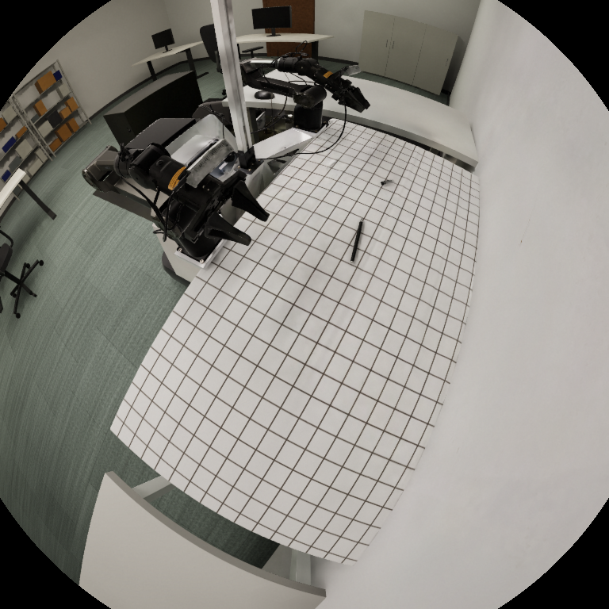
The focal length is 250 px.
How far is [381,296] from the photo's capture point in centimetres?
50.6

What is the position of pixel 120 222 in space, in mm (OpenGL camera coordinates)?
(-1500, 671, -1568)

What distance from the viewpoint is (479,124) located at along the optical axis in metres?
0.787

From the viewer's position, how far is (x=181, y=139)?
2.148ft

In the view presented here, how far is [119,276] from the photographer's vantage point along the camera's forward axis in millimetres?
1384

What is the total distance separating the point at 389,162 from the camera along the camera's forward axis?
673mm

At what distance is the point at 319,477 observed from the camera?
378mm

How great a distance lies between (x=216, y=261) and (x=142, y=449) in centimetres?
45.5

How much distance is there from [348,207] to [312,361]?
15.43 inches

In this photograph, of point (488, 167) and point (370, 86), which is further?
point (370, 86)

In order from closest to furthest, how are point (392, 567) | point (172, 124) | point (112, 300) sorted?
1. point (392, 567)
2. point (172, 124)
3. point (112, 300)

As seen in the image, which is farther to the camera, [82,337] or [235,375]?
[82,337]

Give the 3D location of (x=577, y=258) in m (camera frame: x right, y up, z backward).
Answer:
(0.359, 0.061, -0.179)

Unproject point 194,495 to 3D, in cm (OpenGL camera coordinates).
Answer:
(-21.7, -37.7, -35.5)

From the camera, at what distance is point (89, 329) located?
1.245 metres

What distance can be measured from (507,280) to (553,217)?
0.509 ft

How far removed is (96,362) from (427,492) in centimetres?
176.6

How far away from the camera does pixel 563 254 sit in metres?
0.211

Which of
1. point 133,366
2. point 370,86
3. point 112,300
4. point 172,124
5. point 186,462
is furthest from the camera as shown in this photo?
point 112,300

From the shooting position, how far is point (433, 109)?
884 millimetres

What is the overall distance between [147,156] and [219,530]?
60.22 inches

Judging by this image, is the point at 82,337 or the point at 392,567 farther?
the point at 82,337

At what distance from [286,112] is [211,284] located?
1.496m
